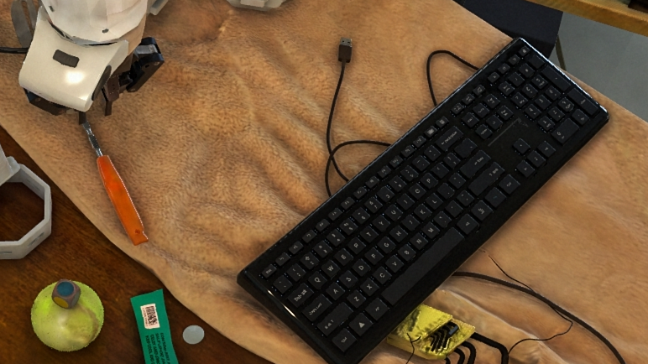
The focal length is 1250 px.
Input: What's the camera depth reading for the yellow green tennis ball at <69, 336>?
Output: 1.10 metres
Input: Estimate depth: the orange handled spatula at <123, 213>.
Output: 1.21 metres
Input: What's the camera depth reading for the usb cable at <346, 49>?
Output: 1.36 metres
